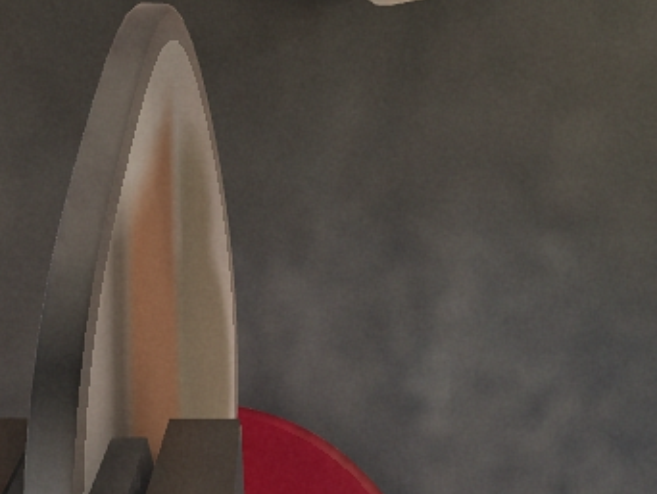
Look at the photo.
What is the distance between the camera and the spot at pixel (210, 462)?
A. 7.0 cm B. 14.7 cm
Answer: A
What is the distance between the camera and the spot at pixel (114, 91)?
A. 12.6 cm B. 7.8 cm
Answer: B
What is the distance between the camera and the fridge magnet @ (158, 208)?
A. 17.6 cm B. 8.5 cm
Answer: B
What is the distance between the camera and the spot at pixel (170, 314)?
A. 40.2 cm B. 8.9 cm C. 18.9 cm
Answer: B
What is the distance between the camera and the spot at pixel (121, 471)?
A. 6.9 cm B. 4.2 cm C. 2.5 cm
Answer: A
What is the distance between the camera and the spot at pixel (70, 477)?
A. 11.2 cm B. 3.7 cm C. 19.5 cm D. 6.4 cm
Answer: D
